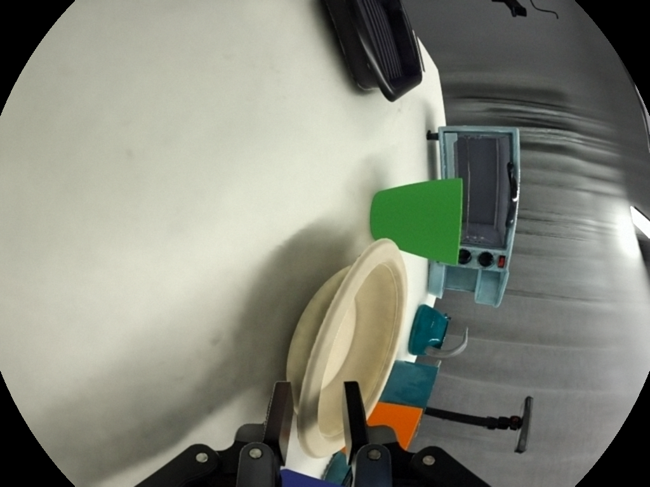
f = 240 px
Please determine whether the teal kettle at (434, 328) is closer to the camera than the black baking tray at (368, 54). Reply YES or NO.
NO

How far off is the surface at (292, 58) from whoever took this picture?
About 4 in from the camera.

Measure how much further back the surface at (366, 206) is relative to the green cup at (419, 222).
Depth difference is 1 in.

what depth is the surface at (107, 359) at
Roughly 2 in.

I want to know how far the surface at (386, 291) is from the camera.
Looks like 8 in.

The surface at (262, 189) vs the surface at (567, 359), which is nearer the lens?
The surface at (262, 189).

Where along the depth axis is the surface at (280, 156), counting from the camera?
Approximately 4 in.

